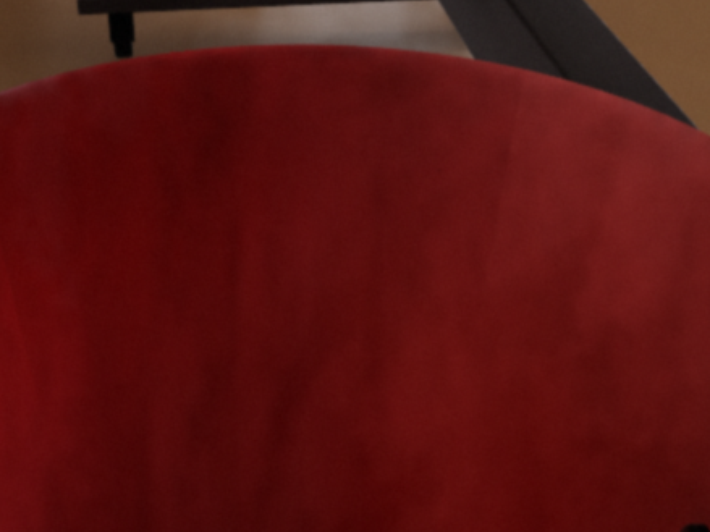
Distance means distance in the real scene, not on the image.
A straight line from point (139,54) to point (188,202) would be 1.322 m long.
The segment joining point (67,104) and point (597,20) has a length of 0.524 m.
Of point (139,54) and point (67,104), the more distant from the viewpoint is point (139,54).
